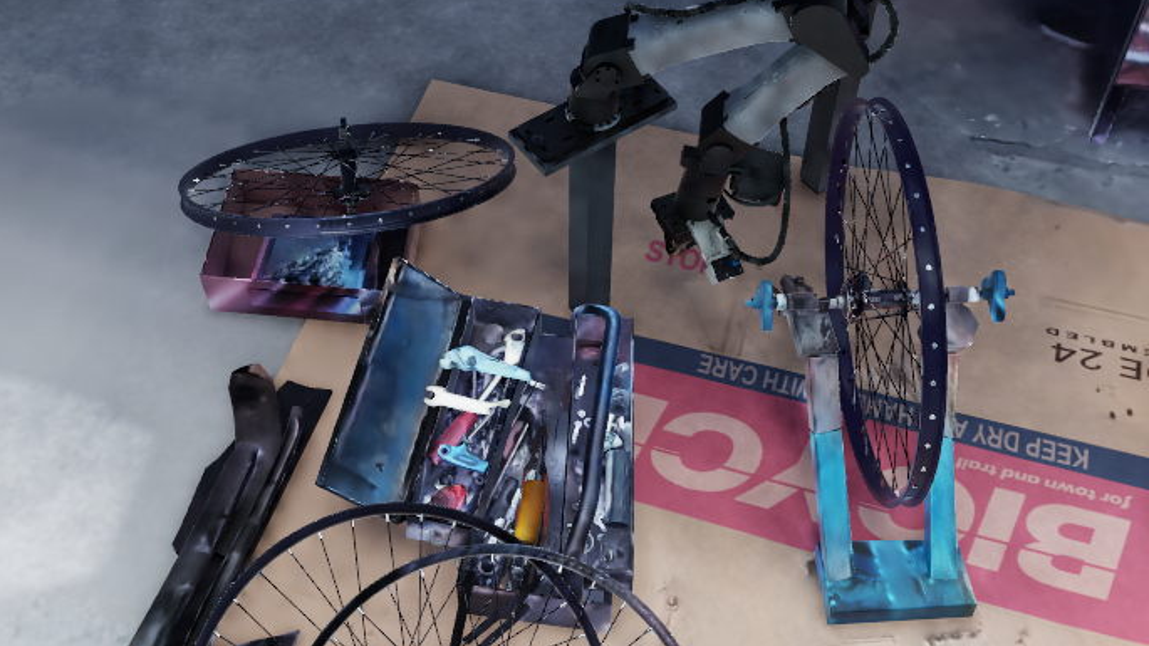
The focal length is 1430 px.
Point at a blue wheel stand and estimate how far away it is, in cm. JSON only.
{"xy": [874, 589], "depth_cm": 181.0}
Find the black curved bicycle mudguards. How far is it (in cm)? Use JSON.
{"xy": [239, 519], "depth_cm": 190.6}
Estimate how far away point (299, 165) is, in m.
2.292
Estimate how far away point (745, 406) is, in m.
2.044
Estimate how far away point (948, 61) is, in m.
2.521
